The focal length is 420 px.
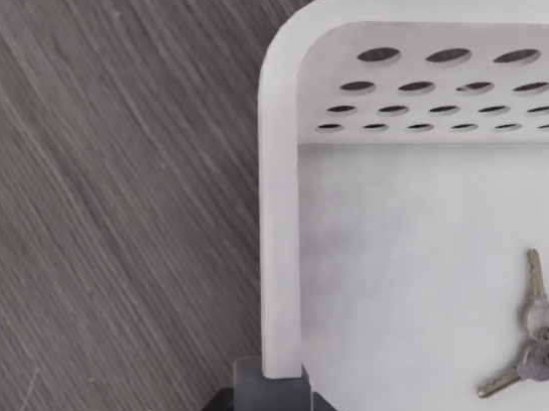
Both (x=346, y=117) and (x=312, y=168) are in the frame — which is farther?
(x=312, y=168)

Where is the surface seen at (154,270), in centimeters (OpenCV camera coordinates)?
(-4.3, 2.3, 15.0)

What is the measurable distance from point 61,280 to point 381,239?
116 millimetres

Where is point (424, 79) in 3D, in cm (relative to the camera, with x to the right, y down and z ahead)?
(3.5, -3.0, 10.0)

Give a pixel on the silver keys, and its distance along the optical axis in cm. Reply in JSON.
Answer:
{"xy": [544, 311], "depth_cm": 15.6}

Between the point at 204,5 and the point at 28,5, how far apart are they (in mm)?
63

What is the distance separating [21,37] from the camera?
148mm

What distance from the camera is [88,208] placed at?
14.8 cm

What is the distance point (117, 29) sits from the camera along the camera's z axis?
0.152 metres

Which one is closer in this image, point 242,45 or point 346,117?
point 346,117

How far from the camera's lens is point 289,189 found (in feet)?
0.234

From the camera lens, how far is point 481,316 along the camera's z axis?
15.9cm

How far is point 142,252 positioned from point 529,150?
0.150 m

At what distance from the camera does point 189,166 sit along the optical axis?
0.153 metres

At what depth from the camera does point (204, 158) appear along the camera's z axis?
0.504 ft

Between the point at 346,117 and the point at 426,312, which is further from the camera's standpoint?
the point at 426,312

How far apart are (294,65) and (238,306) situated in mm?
102

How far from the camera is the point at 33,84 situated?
148 millimetres
